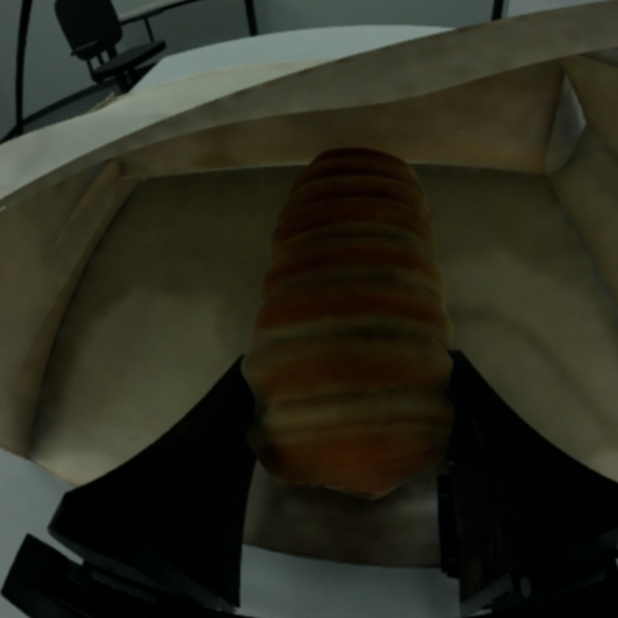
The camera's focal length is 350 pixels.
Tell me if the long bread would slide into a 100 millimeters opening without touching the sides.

yes

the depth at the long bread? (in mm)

The long bread has a depth from the camera of 113 millimeters.

